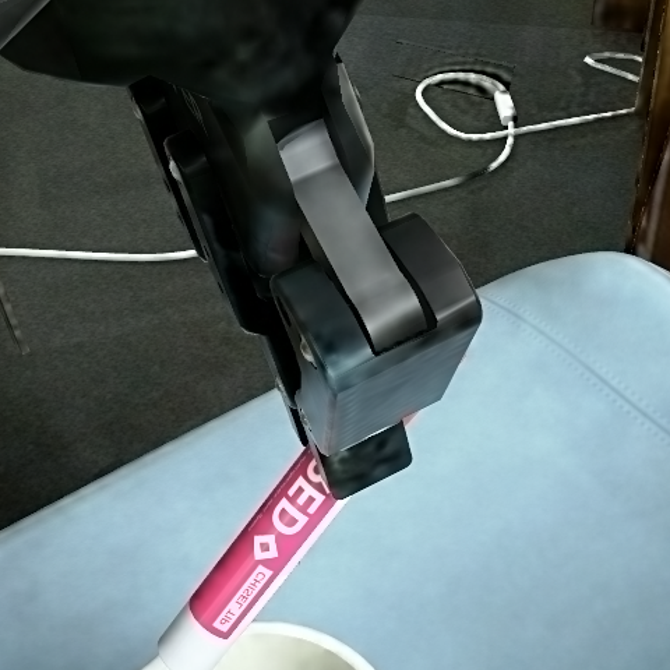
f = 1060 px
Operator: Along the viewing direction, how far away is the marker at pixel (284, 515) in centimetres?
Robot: About 26.7 cm.
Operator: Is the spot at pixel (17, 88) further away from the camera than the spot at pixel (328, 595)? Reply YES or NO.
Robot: YES.
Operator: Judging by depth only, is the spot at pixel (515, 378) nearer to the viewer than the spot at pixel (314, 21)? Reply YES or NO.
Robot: NO.
